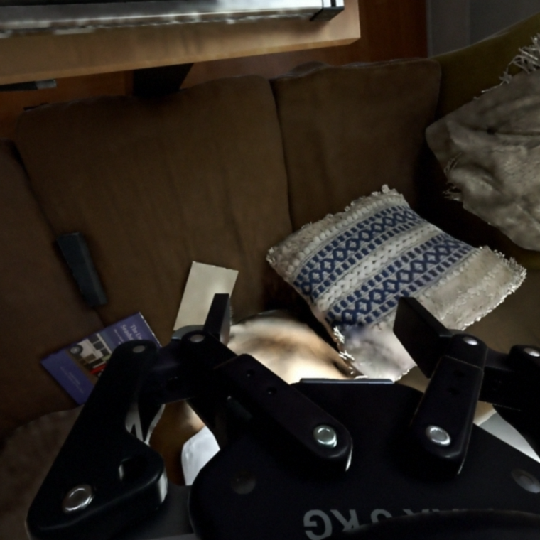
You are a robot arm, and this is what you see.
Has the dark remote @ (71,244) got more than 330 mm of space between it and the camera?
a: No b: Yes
b
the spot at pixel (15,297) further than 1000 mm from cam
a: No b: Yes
a
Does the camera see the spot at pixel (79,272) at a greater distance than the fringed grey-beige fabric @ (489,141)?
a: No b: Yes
a
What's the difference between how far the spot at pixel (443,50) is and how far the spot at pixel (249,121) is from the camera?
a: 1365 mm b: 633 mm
b
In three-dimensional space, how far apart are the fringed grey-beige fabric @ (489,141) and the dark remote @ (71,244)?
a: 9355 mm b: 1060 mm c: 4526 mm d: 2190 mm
b
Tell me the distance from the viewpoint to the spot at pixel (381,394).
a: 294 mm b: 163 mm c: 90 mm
c
